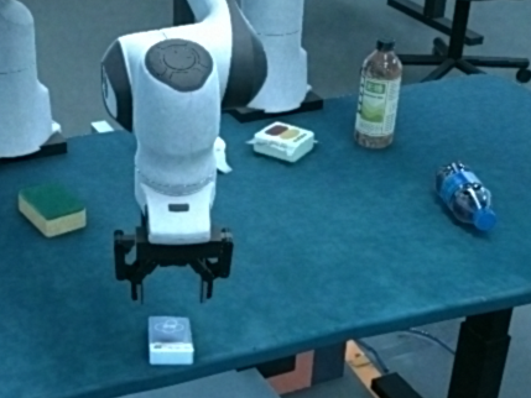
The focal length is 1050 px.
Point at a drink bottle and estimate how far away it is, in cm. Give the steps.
Position in the image: (370, 124)
Edges: (372, 148), (384, 51)
Apparent size = √((384 − 372)² + (148 − 51)²) = 98 px
Actual size ≈ 16.8 cm
Distance = focal length × actual size ÷ apparent size = 1050 × 16.8 ÷ 98 = 180.0 cm
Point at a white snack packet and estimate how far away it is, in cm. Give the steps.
Position in the image: (271, 139)
Edges: (256, 133), (310, 149)
Apparent size = √((310 − 256)² + (149 − 133)²) = 56 px
Actual size ≈ 9.7 cm
Distance = focal length × actual size ÷ apparent size = 1050 × 9.7 ÷ 56 = 181.9 cm
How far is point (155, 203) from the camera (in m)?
1.092
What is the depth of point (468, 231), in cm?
155.2
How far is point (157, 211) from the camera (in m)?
1.086
